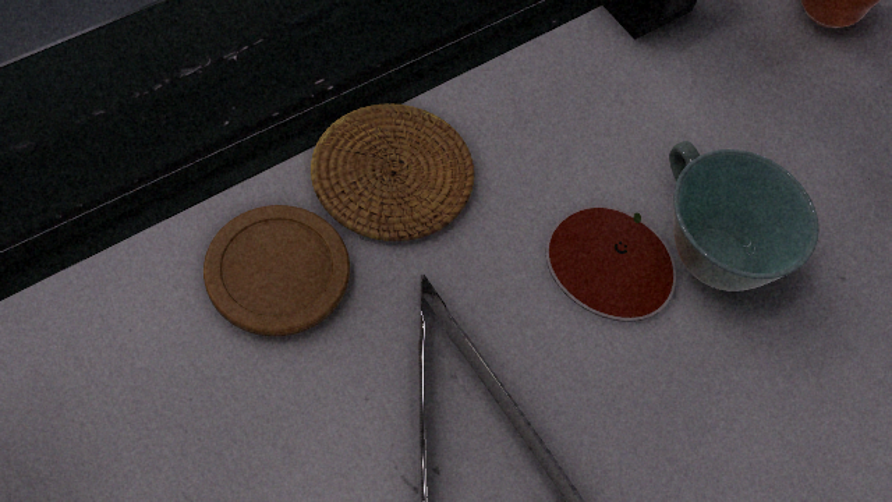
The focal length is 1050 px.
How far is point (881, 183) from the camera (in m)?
0.741
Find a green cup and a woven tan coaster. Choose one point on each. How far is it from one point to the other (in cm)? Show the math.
Green cup: at (753, 207), depth ≈ 68.9 cm
Woven tan coaster: at (363, 154), depth ≈ 70.4 cm
Difference across the image ≈ 26.1 cm
Depth difference = 70.4 - 68.9 = 1.5 cm
Distance = √(difference across the image² + depth difference²) = √(26.1² + 1.5²) = 26.1 cm
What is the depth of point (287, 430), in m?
0.613
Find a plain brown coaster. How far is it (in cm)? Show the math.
Position in the image: (298, 258)
Edges: (203, 271), (349, 271)
Size in pixels = 349 - 203 = 146 px
Physical size ≈ 9.0 cm
Depth = focal length × physical size / size in pixels = 1050 × 9.0 / 146 = 64.7 cm
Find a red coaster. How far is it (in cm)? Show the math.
Position in the image: (604, 275)
Edges: (564, 216), (660, 312)
Size in pixels = √((660 - 564)² + (312 - 216)²) = 136 px
Physical size ≈ 9.0 cm
Depth = focal length × physical size / size in pixels = 1050 × 9.0 / 136 = 69.5 cm
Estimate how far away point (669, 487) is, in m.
0.617
